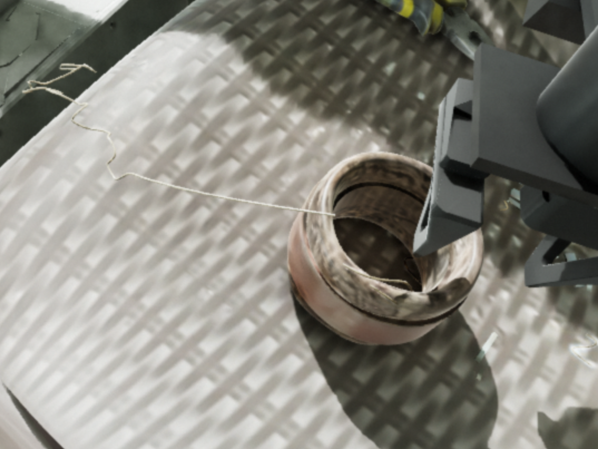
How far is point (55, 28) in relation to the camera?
1.810 ft

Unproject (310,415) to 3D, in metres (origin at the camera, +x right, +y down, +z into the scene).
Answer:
(0.005, 0.098, 0.288)

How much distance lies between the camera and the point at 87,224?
0.304 m

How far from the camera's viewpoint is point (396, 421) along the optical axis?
304mm

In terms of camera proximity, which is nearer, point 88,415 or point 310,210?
point 88,415

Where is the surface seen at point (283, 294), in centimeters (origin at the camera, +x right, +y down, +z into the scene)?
(-0.9, 4.1, 32.7)

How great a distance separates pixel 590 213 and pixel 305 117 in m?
0.218

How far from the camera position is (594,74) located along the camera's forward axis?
0.628 feet

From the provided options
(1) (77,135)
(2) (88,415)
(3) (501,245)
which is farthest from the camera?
(3) (501,245)

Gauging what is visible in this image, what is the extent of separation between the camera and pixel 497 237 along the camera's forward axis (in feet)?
1.279

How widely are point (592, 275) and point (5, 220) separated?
0.953 feet

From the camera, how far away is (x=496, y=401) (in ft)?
1.078

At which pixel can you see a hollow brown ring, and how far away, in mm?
(331, 301), 291 mm

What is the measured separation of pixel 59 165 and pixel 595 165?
26.8cm

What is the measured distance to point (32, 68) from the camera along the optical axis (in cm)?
51.5

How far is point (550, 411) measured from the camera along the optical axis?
1.087ft

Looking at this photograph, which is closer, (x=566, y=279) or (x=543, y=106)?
(x=543, y=106)

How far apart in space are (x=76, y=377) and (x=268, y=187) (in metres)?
0.165
